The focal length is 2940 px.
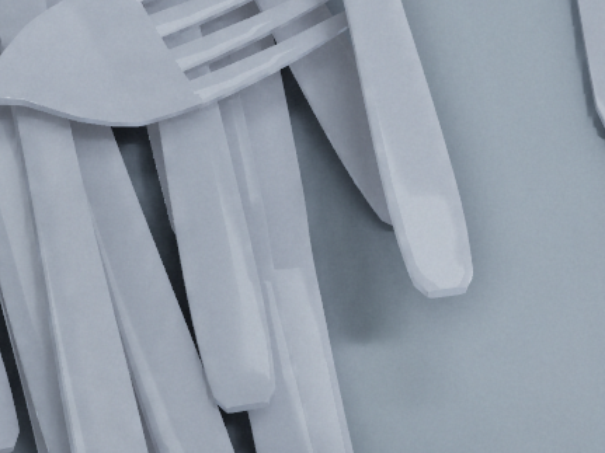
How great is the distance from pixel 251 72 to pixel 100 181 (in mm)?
27

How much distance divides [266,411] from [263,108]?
50 millimetres

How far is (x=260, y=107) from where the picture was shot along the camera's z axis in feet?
1.379

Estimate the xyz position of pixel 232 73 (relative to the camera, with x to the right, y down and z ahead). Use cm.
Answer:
(-1.0, -2.2, 41.5)

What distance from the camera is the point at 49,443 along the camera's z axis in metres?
0.384

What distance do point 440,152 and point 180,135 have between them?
0.123ft

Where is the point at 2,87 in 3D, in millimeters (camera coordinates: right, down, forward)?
(-41, -19, 403)

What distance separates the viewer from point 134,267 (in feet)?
1.315

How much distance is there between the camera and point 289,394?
39.4 centimetres

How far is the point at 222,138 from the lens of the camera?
0.412 m

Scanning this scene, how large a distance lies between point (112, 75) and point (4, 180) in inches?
0.90

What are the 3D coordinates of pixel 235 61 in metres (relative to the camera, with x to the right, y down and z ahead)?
(-0.010, -0.024, 0.424)

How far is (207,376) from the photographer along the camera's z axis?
0.394m

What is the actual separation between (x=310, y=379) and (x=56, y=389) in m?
0.035

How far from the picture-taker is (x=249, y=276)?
0.401 m

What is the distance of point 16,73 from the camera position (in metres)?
0.406

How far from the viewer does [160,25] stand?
419 mm
